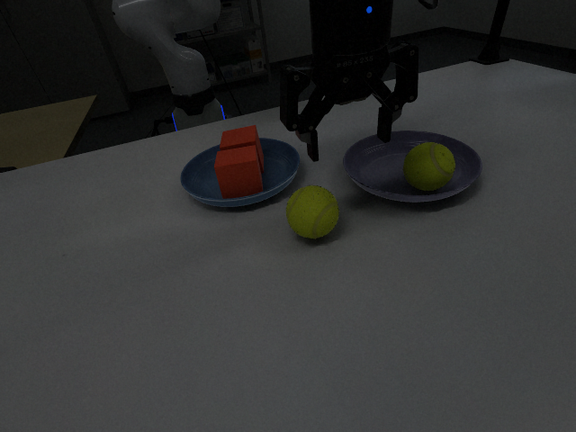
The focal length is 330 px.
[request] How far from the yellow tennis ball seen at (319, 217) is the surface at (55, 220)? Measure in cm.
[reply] I get 44.1 centimeters.
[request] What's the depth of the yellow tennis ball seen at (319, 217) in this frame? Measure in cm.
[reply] About 39.4 centimeters.
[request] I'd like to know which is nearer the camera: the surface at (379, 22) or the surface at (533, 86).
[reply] The surface at (379, 22).
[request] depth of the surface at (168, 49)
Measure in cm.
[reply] Close to 82.1 centimeters.
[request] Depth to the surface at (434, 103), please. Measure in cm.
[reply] Approximately 73.8 centimeters.
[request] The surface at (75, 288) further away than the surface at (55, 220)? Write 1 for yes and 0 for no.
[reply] 0
